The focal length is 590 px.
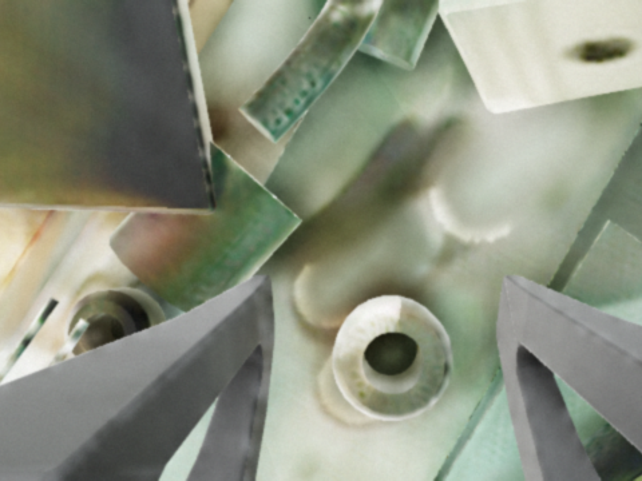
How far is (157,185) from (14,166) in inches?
0.96

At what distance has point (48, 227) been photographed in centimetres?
12.1

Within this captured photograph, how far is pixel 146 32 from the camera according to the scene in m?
0.104

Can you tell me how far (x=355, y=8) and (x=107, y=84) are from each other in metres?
0.047

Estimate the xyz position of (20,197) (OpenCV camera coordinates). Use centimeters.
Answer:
(-5.2, -0.8, 10.5)

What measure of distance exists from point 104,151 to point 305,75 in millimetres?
38

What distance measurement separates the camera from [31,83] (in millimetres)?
104

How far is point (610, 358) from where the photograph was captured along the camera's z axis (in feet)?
0.218

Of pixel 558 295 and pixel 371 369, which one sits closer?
pixel 558 295

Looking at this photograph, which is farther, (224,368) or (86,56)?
(86,56)

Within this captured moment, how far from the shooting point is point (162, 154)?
10.5cm

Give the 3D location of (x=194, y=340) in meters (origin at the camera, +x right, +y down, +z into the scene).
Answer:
(-0.015, 0.012, 0.071)

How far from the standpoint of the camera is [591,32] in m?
0.094

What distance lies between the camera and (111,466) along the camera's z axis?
0.159 feet

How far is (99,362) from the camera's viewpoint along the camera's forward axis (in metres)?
0.063

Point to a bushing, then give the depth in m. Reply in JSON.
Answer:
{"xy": [381, 405], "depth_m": 0.112}

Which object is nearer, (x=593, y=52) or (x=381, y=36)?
(x=593, y=52)

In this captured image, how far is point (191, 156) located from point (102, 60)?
0.073 feet
